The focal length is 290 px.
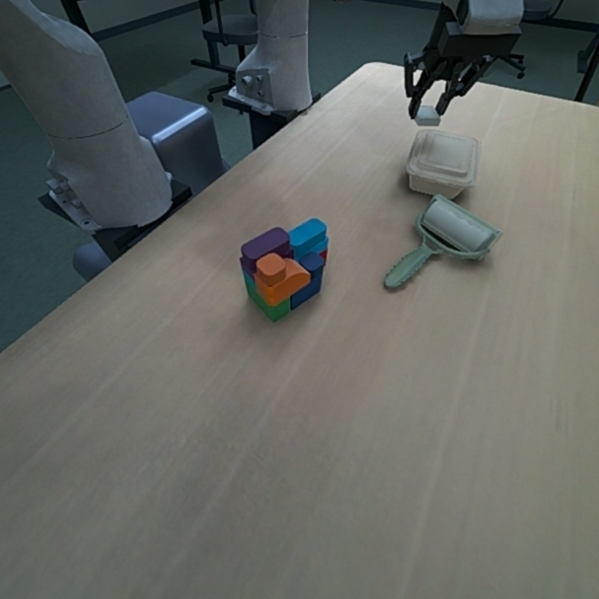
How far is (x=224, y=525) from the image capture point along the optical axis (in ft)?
0.899

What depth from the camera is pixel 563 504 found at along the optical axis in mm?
286

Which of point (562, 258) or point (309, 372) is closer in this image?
point (309, 372)

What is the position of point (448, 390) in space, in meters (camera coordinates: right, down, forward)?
(0.177, 0.108, 0.349)

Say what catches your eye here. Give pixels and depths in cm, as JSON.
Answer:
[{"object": "beige lidded food container", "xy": [419, 185], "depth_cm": 55.1}, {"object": "green lint roller", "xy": [465, 224], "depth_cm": 44.8}, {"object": "colourful toy block tower", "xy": [272, 263], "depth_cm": 33.0}]

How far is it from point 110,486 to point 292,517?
0.182 meters

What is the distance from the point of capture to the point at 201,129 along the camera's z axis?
70.8cm

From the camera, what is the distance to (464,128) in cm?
71.4

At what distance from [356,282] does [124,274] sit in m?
0.351

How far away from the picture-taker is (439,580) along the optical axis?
0.835 ft

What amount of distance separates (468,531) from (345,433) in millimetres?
135

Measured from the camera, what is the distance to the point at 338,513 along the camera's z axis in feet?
0.919

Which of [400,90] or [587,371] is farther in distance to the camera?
[400,90]

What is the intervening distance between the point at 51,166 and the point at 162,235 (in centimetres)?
18.7

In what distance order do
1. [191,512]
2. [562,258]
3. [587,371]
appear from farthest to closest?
[562,258] → [587,371] → [191,512]

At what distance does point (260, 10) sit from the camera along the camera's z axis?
603 millimetres

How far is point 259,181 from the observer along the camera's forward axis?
1.912ft

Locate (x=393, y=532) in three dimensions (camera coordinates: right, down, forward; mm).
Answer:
(87, 216, 273)
